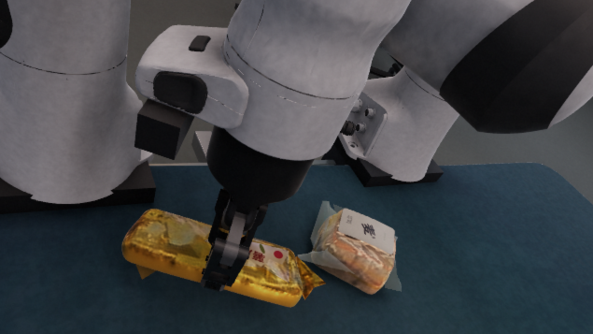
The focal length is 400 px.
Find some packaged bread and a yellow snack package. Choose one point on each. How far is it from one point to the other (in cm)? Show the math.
Packaged bread: pixel (341, 251), depth ≈ 47.2 cm
Yellow snack package: pixel (188, 239), depth ≈ 36.9 cm
Gap across the image ≈ 15.8 cm
Depth gap = 47.2 - 36.9 = 10.3 cm
Straight-line distance = √(gap across the image² + depth gap²) = √(15.8² + 10.3²) = 18.9 cm
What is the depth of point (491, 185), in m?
0.784
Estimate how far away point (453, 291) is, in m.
0.550
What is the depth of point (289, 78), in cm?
20.7
